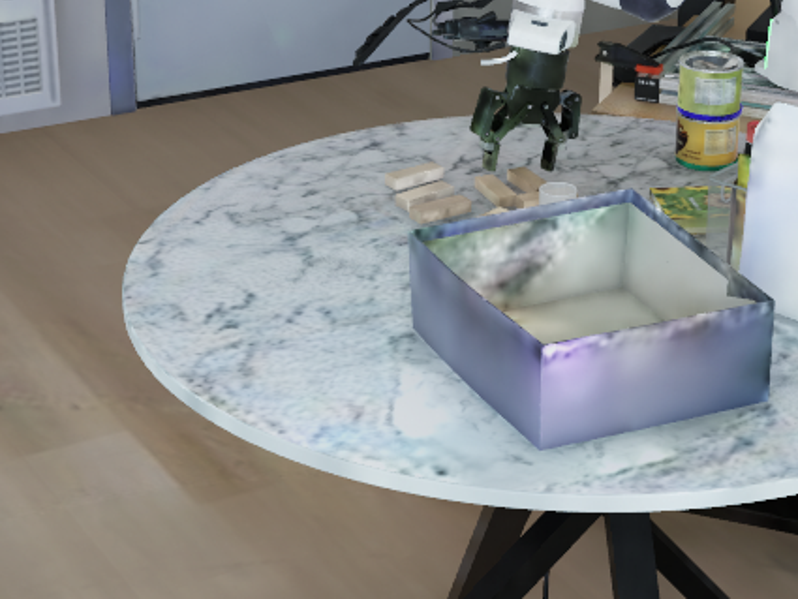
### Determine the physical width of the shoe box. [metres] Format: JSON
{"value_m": 0.35}

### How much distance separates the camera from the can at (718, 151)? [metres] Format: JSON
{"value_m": 2.65}

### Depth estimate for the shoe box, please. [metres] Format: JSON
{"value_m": 1.94}

